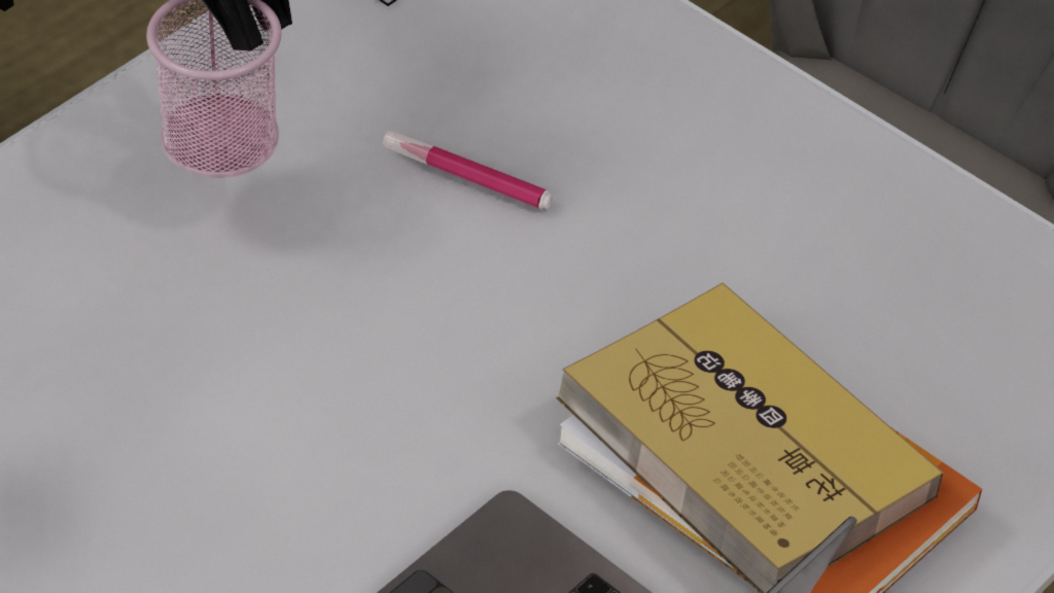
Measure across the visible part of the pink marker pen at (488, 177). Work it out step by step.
Real span ≈ 9.7 cm
Edge pixels: (427, 154), (551, 202)
Apparent span = √((551 - 427)² + (202 - 154)²) = 133 px
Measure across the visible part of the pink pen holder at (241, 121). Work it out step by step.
Real span ≈ 7.7 cm
Edge pixels: (158, 89), (275, 89)
Apparent span = 275 - 158 = 117 px
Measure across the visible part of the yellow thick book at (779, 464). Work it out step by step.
Real span ≈ 20.5 cm
Edge pixels: (638, 329), (863, 544)
Apparent span = √((863 - 638)² + (544 - 329)²) = 311 px
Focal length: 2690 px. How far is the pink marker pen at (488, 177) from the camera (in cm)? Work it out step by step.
Distance = focal length · real span / apparent span = 2690 · 9.7 / 133 = 196.2 cm
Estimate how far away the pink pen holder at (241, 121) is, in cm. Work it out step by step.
Distance = focal length · real span / apparent span = 2690 · 7.7 / 117 = 177.0 cm
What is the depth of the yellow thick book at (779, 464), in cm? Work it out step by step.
Distance = focal length · real span / apparent span = 2690 · 20.5 / 311 = 177.3 cm
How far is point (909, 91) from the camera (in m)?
2.413
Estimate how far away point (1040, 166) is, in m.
2.355
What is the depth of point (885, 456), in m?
1.680
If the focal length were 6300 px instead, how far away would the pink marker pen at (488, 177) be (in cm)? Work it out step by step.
Distance = focal length · real span / apparent span = 6300 · 9.7 / 133 = 459.5 cm
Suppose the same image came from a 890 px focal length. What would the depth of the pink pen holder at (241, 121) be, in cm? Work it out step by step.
Distance = focal length · real span / apparent span = 890 · 7.7 / 117 = 58.6 cm
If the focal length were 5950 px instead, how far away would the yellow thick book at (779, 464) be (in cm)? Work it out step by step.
Distance = focal length · real span / apparent span = 5950 · 20.5 / 311 = 392.2 cm
